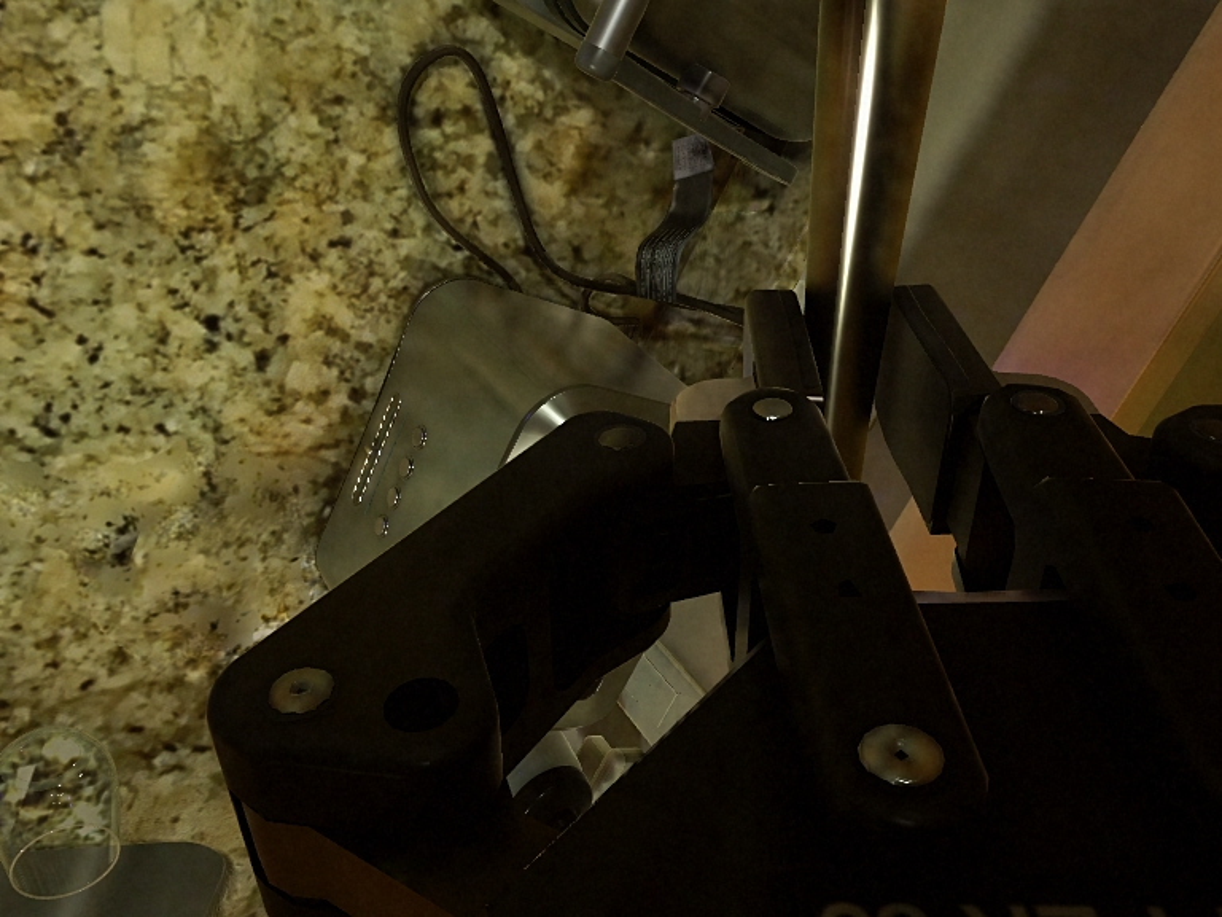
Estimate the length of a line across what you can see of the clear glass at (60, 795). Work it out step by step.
Real size ≈ 11.4 cm
Opposite edges: (60, 725), (60, 897)
Size in the image = 897 − 725 = 172 px
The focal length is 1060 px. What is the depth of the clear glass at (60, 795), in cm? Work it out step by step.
Depth = focal length × real size / size in the image = 1060 × 11.4 / 172 = 70.3 cm
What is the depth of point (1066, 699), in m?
0.085
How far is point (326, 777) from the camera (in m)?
0.080
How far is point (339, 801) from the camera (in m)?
0.081
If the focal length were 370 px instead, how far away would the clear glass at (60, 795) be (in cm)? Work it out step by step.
Depth = focal length × real size / size in the image = 370 × 11.4 / 172 = 24.5 cm
